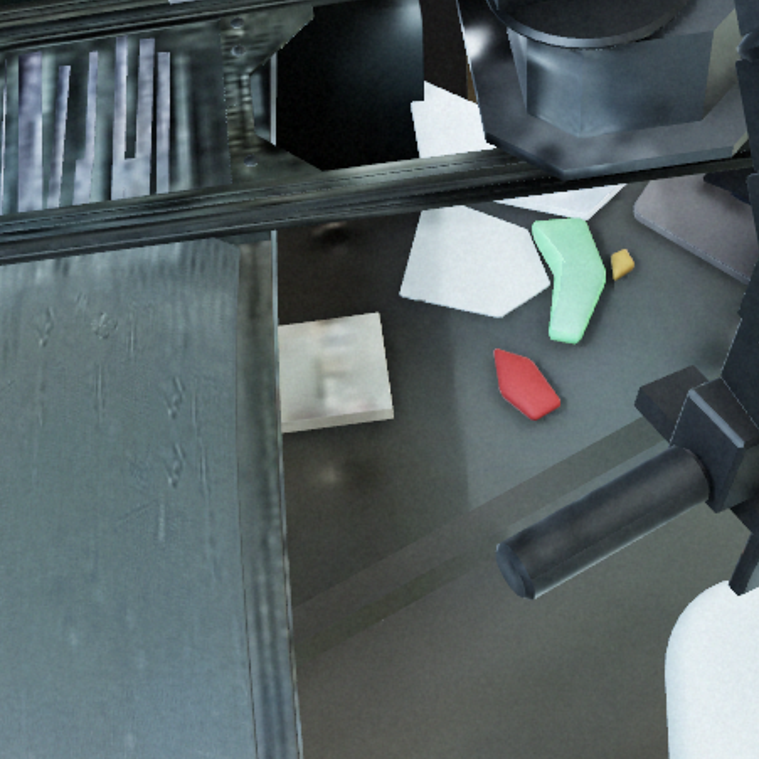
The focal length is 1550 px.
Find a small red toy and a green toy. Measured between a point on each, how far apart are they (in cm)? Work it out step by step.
Small red toy: at (514, 384), depth ≈ 92.5 cm
Green toy: at (574, 236), depth ≈ 97.1 cm
Difference across the image ≈ 10.4 cm
Depth difference = 97.1 - 92.5 = 4.6 cm
Distance = √(difference across the image² + depth difference²) = √(10.4² + 4.6²) = 11.4 cm
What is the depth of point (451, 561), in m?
0.914
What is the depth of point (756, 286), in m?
0.524
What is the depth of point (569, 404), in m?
0.926
